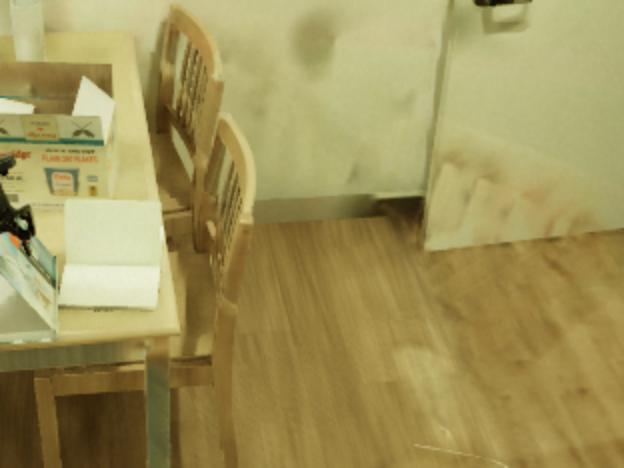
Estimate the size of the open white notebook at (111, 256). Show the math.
Actual size: about 24.9 cm
Edge pixels: (111, 200), (111, 311)
Apparent size = 311 - 200 = 111 px
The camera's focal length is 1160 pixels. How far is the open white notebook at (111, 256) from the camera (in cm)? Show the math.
Depth = focal length * actual size / apparent size = 1160 * 24.9 / 111 = 260.2 cm
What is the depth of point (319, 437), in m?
3.206
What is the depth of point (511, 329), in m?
3.587
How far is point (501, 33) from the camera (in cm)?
343.0
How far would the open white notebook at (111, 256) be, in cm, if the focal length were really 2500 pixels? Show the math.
Depth = focal length * actual size / apparent size = 2500 * 24.9 / 111 = 560.8 cm
